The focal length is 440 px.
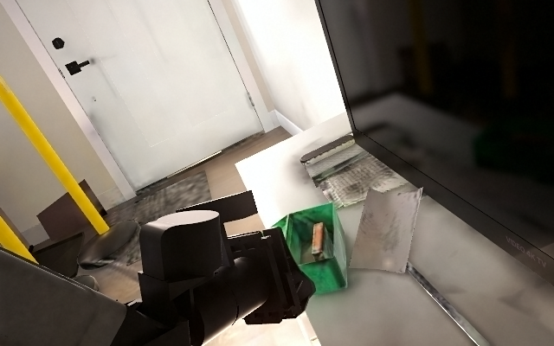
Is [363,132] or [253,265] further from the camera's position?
[363,132]

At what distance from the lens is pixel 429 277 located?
60.9 centimetres

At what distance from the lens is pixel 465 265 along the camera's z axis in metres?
0.602

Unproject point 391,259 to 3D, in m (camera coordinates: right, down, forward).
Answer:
(0.169, 0.128, 0.652)

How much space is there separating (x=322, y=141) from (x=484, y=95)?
665mm

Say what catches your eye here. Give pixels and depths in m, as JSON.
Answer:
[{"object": "thin curved sheet", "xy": [383, 233], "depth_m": 0.702}, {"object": "magazine", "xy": [329, 188], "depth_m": 0.899}, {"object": "elongated rounded bar", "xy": [328, 147], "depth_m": 1.002}]

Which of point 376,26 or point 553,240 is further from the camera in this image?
point 376,26

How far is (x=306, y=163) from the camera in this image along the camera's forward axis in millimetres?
989

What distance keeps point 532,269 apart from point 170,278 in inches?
15.85

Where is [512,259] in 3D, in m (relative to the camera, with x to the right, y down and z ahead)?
(0.309, 0.114, 0.581)

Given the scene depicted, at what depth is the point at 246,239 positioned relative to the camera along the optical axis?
48.7 cm

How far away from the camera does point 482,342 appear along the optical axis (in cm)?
48.7

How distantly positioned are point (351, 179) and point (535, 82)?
0.526m

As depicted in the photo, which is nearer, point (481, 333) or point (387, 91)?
point (481, 333)

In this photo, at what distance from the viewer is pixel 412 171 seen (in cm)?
71.2

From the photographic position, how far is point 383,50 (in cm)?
63.2

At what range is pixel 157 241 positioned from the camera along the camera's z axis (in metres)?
0.370

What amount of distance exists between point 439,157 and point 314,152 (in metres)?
0.422
